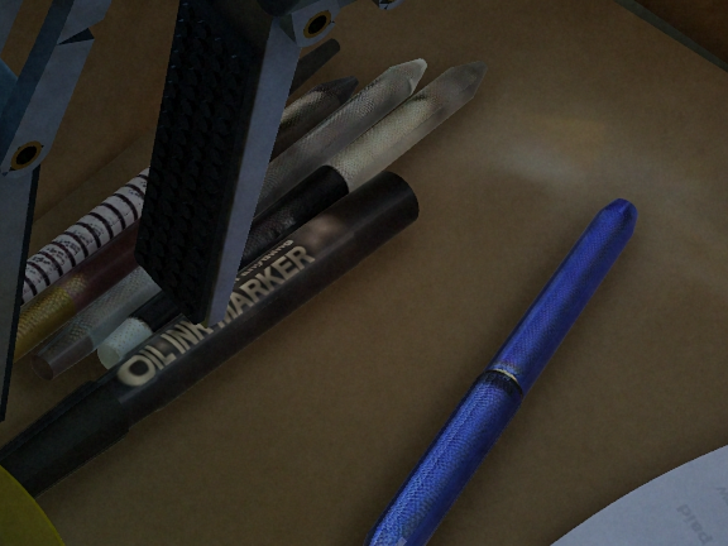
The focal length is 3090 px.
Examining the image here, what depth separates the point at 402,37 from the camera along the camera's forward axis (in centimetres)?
79.4

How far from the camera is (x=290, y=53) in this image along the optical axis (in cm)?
53.6

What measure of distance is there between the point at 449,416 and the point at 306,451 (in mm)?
34

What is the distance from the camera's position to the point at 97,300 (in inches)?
27.79

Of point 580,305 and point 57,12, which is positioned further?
point 580,305

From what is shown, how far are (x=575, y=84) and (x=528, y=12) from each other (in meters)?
0.027

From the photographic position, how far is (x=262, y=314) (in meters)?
0.706

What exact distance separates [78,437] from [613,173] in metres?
0.173

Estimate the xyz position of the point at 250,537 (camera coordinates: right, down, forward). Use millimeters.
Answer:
(-25, 58, 682)

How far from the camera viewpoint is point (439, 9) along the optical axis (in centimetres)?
80.3

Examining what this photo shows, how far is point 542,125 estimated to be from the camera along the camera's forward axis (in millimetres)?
782

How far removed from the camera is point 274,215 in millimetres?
729

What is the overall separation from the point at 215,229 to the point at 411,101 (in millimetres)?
206

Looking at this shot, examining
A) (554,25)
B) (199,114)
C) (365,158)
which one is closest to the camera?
(199,114)

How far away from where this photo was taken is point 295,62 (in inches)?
21.23

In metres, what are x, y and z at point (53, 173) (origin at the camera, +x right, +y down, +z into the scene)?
(-0.072, -0.023, 0.721)

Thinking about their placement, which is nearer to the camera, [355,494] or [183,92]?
[183,92]
